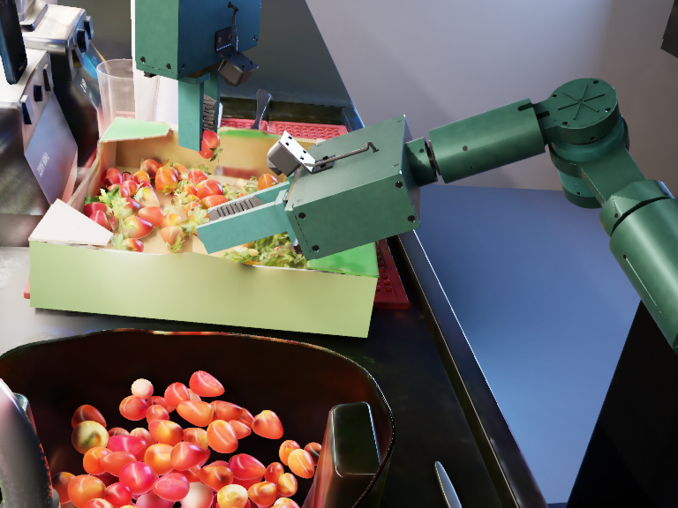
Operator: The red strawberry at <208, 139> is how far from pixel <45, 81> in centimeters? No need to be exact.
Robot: Just about 25 cm.
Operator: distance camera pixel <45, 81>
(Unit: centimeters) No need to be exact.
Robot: Its depth is about 92 cm.
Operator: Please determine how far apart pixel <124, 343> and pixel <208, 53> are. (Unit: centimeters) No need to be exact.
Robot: roughly 27 cm
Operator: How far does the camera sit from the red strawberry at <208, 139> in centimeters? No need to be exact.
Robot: It's about 80 cm away.
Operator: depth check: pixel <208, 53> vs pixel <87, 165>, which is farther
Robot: Pixel <87, 165>, by depth.
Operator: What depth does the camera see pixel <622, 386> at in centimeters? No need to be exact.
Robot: 97 cm from the camera.
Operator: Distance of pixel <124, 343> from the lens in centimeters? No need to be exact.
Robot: Depth: 68 cm.
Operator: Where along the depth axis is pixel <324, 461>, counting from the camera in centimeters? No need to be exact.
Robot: Around 60 cm.
